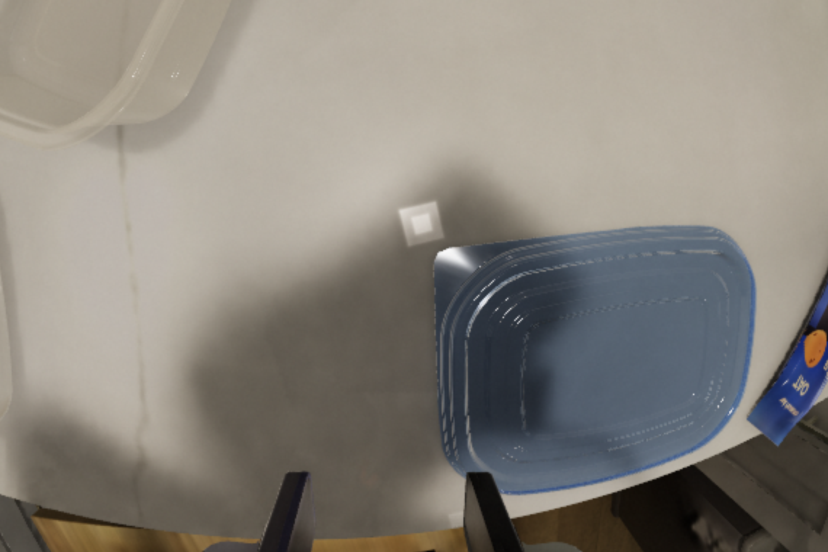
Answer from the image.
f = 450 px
The fingertips would draw level with the blue small packet after a forward move of 0.057 meters.
From the hand camera's perspective, the blue small packet is offset from the gripper centerline by 0.002 meters up.
With the gripper as reference, the blue lunch box lid sits to the right.
Counting only the direction the gripper points, pixel 371,408 is ahead of the jaw tips by 0.068 meters.
